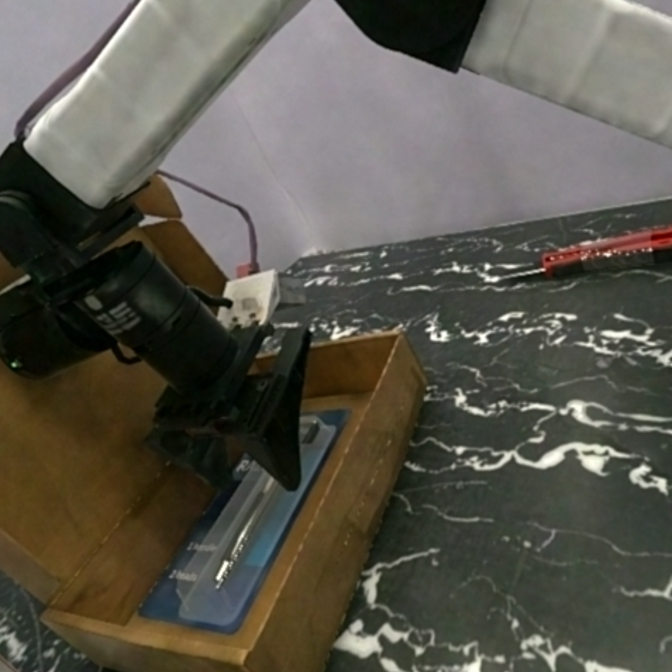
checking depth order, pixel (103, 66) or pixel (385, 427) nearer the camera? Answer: pixel (103, 66)
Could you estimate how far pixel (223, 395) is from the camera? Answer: 14.8in
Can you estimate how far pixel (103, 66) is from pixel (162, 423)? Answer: 9.6in
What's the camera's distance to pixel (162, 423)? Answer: 15.9in
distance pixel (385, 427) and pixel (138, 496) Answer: 8.0in
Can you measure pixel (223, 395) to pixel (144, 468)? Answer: 5.0in
